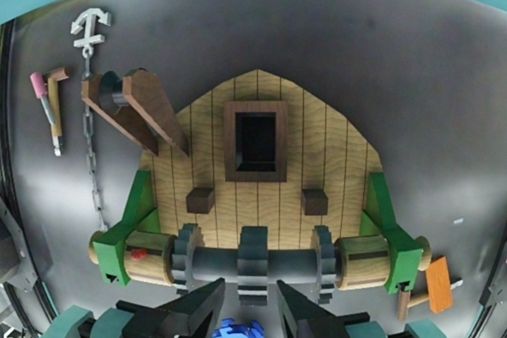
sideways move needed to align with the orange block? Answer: About 10.0 inches to the right.
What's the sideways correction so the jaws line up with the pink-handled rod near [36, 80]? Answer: I'd say 11.6 inches to the left.
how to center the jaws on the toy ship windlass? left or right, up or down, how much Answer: The offset is 0.1 inches to the left and 0.5 inches up.
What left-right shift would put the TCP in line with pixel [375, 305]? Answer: 6.5 inches to the right to line up with pixel [375, 305].
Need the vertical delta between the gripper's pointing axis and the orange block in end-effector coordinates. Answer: Roughly 4.0 inches down.
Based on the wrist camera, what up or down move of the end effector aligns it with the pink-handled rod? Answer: Just 7.1 inches up.
